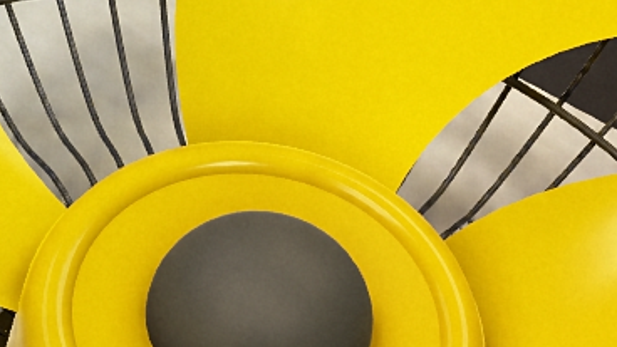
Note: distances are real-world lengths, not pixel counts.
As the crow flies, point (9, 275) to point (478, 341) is 0.079 m.
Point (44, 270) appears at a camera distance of 0.501 m.
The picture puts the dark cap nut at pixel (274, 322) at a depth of 0.485 m.
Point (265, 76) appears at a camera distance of 0.546 m.
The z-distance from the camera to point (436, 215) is 0.688 m.
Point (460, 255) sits 0.524 m from the camera.
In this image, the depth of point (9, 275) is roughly 0.516 m.
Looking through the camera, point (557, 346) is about 0.525 m away.
